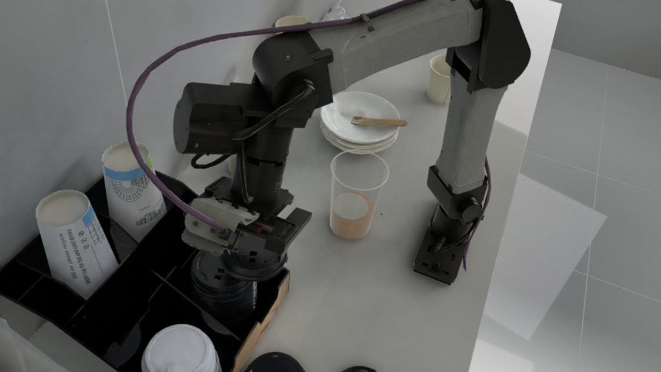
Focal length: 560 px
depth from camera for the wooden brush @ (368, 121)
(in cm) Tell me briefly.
Around 110.5 centimetres.

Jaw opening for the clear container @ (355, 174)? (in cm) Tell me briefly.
The clear container @ (355, 174): about 7.9 centimetres.

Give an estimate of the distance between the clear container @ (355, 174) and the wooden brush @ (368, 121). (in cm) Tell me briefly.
Estimated: 20.4 centimetres.

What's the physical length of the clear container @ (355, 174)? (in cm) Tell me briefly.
Estimated 15.0 centimetres.

